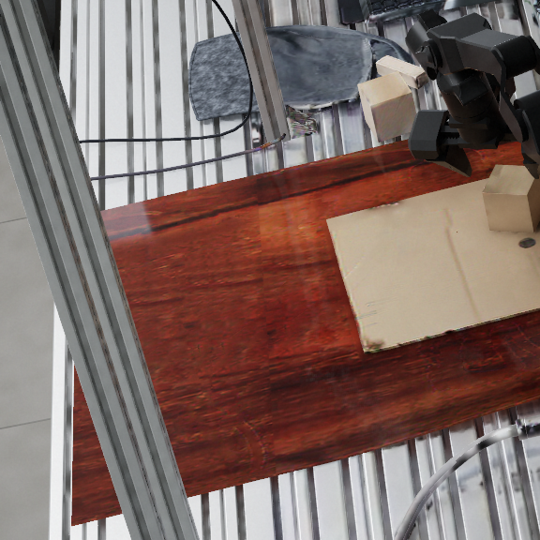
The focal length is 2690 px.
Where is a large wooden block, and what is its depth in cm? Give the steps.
Pixel: (517, 203)
Edge pixels: (514, 165), (514, 231)
Span in the image = 231 − 165 = 66 px
Real span ≈ 8.4 cm
Distance = focal length × real span / span in the image = 2690 × 8.4 / 66 = 342.4 cm
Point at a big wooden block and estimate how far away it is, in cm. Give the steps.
Pixel: (381, 101)
Edge pixels: (378, 76), (398, 135)
Span in the image = √((398 − 378)² + (135 − 76)²) = 62 px
Real span ≈ 8.4 cm
Distance = focal length × real span / span in the image = 2690 × 8.4 / 62 = 364.5 cm
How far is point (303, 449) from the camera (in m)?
3.115
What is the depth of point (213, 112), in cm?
370.5
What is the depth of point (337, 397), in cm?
317.8
